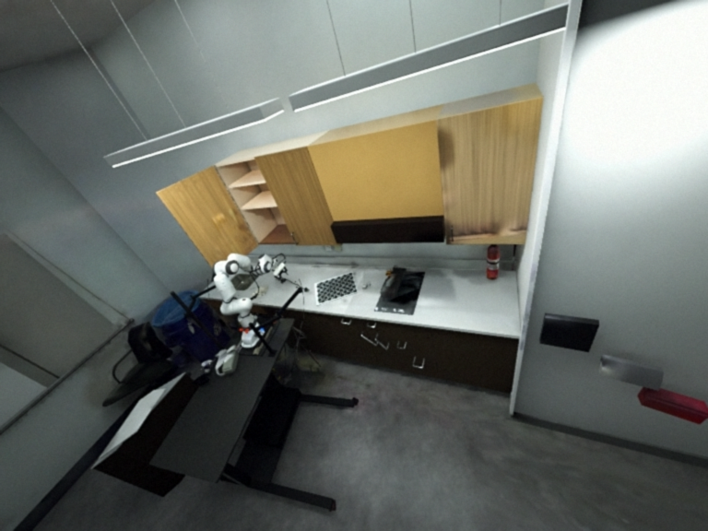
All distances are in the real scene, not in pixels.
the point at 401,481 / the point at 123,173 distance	12.1 feet
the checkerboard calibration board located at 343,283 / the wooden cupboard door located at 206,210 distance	4.2 feet
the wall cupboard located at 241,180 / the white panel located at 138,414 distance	6.7 feet
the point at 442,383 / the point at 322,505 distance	4.3 feet
